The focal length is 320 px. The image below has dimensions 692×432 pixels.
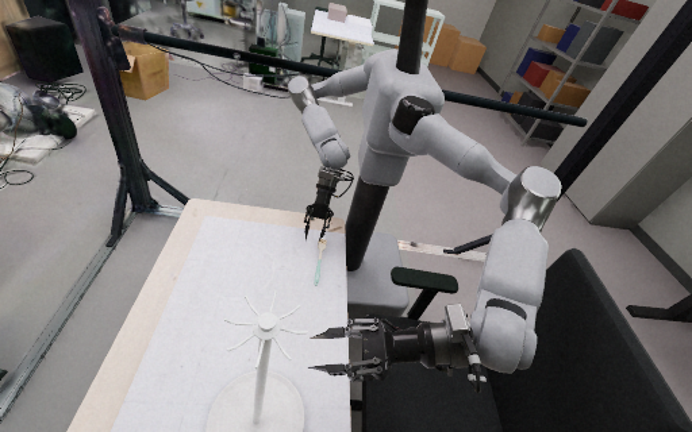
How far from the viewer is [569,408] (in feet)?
2.63

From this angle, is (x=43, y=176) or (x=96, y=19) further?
(x=43, y=176)

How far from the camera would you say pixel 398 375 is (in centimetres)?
106.2

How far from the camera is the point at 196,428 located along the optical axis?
0.68 metres

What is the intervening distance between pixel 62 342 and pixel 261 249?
3.271 ft

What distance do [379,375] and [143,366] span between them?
597mm

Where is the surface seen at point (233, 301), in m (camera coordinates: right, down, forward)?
(-0.322, 0.245, 0.912)

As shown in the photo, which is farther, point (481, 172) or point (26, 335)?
point (26, 335)

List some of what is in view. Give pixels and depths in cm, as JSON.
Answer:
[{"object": "white hook stand", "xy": [257, 389], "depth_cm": 57.2}]

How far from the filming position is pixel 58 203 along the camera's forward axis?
5.966 feet

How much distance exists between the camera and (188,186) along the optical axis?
212.7 cm

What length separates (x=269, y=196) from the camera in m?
2.22

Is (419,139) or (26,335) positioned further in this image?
(26,335)

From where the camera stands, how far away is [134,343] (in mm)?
798

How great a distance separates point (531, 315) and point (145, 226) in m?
1.95

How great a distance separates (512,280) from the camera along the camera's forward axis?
1.749 feet

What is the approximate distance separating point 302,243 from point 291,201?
113.8 cm

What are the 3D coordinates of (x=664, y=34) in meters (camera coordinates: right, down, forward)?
(1.283, -0.733, 1.287)
